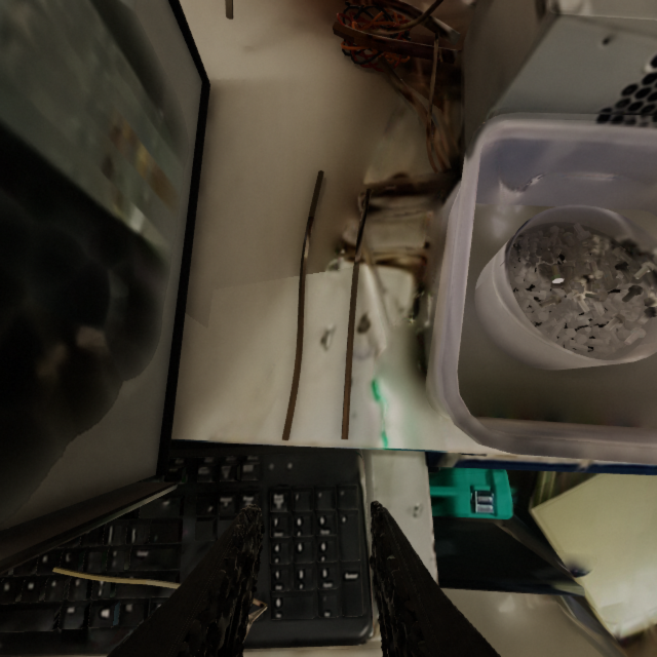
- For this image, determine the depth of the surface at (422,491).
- Approximately 27.3 cm
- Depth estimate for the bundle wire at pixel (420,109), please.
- Approximately 25.0 cm
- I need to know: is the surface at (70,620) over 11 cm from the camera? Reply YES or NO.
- YES
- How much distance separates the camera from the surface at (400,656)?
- Approximately 5.9 cm
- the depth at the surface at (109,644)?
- Approximately 24.0 cm
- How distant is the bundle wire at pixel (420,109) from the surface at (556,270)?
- Approximately 17.4 cm
